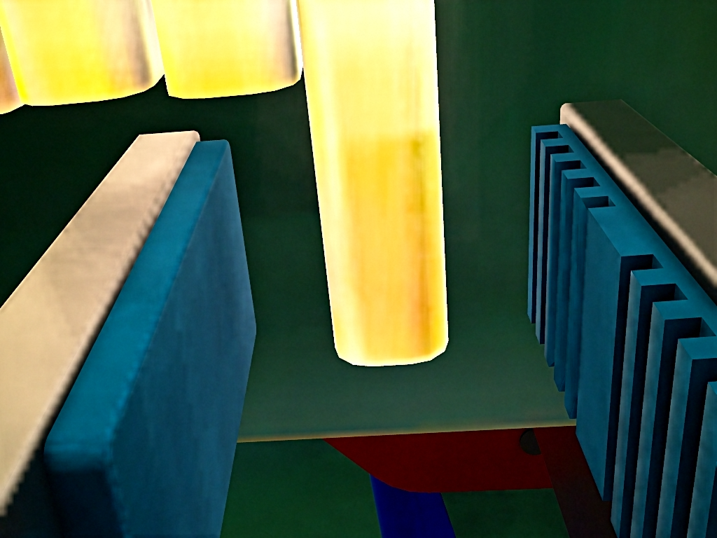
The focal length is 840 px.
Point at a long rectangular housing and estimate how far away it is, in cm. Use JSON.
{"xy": [367, 97], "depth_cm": 7.2}
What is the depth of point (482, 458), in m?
0.724
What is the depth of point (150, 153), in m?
0.074
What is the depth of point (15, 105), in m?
0.075
